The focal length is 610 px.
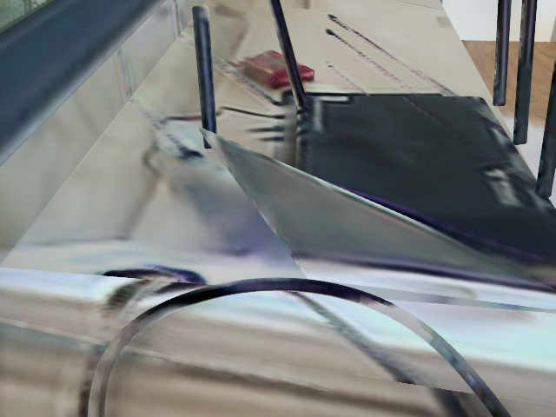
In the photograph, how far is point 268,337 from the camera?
0.785ft

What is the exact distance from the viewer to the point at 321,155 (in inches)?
19.87

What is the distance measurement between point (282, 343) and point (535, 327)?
14.1 centimetres

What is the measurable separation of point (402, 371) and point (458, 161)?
0.304 m

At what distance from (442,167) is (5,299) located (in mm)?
349

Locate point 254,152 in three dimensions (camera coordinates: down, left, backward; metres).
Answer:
(-0.041, 0.018, -0.450)

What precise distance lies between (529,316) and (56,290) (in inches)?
9.12

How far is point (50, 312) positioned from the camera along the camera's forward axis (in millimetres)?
234

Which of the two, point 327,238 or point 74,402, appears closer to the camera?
point 74,402

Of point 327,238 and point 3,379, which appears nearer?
point 3,379

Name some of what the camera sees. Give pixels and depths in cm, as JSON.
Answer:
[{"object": "grey triangular panel", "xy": [345, 221], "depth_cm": 40.3}]

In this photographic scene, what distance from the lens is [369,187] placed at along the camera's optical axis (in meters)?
0.460

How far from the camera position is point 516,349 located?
0.265 m

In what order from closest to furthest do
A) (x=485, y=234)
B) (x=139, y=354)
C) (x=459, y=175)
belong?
1. (x=139, y=354)
2. (x=485, y=234)
3. (x=459, y=175)

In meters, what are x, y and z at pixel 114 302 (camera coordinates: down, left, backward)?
(0.039, 0.068, -0.253)

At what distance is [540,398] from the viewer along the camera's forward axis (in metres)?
0.219

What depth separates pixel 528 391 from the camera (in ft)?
0.734

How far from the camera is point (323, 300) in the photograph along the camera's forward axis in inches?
11.61
